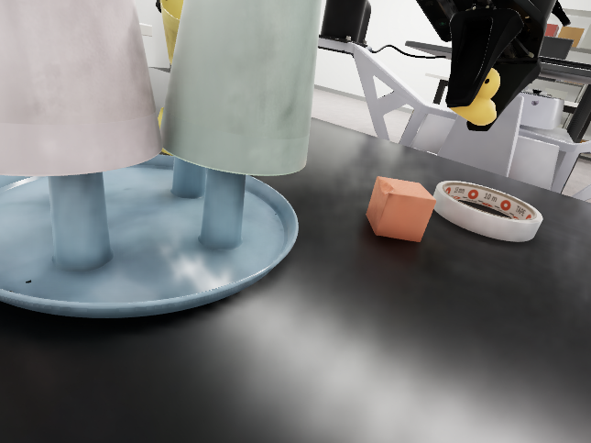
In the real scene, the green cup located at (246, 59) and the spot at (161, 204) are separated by 5.1 inches, point to point.
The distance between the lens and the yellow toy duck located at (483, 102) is 11.8 inches.
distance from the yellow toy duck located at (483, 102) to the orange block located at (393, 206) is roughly 5.5 inches
